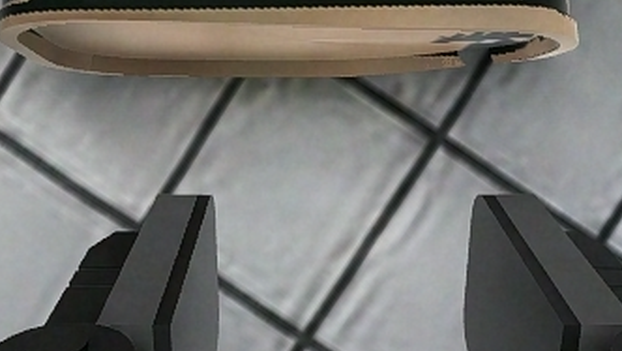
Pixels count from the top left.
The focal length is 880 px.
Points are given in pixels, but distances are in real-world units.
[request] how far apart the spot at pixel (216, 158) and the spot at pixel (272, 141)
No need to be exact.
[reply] 0.01 m
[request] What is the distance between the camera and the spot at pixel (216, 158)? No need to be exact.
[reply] 0.17 m
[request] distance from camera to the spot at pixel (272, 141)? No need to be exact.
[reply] 0.17 m
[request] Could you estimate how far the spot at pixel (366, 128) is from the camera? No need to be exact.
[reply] 0.17 m
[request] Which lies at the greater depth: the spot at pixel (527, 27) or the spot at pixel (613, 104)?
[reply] the spot at pixel (613, 104)
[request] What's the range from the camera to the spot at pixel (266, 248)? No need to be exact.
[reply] 0.17 m
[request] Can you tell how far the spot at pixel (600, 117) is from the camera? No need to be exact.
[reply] 0.17 m
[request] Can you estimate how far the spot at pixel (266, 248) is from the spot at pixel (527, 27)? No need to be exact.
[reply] 0.07 m
